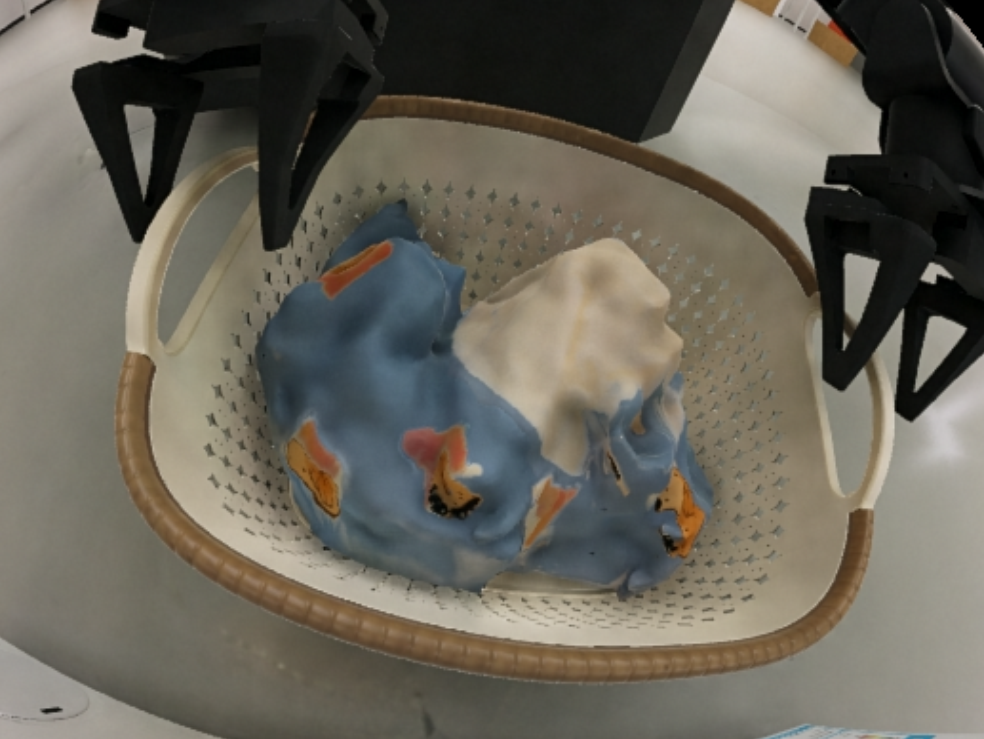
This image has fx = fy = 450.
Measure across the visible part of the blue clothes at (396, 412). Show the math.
Real size ≈ 9.2 cm
Edge pixels: (279, 457), (468, 385)
Size in the image = √((468 − 279)² + (457 − 385)²) = 202 px
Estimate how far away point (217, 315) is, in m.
0.158
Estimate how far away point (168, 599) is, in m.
0.220
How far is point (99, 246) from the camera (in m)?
0.310
